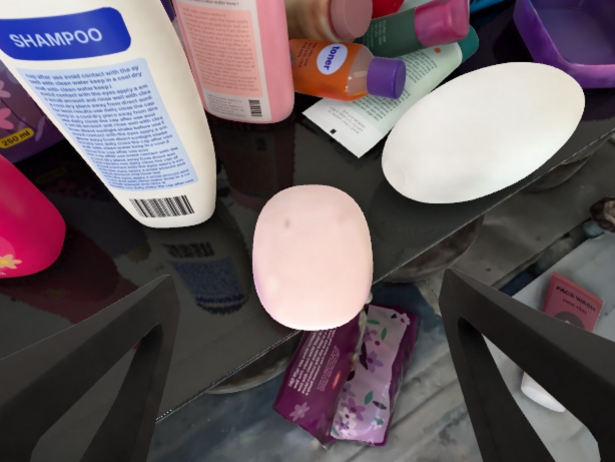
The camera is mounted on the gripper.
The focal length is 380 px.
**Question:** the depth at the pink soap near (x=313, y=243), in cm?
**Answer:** Somewhere near 19.4 centimeters.

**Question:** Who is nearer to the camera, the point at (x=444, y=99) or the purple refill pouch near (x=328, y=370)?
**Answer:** The point at (x=444, y=99), it seems.

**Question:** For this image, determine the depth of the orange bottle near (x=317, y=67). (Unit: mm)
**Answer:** It's roughly 259 millimeters from the lens.

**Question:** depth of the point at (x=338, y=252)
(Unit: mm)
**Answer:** 192 millimeters from the camera.

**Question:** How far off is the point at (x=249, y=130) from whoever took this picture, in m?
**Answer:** The depth is 0.272 meters.

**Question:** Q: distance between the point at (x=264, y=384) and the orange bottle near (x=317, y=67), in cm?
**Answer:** About 35.8 centimeters.

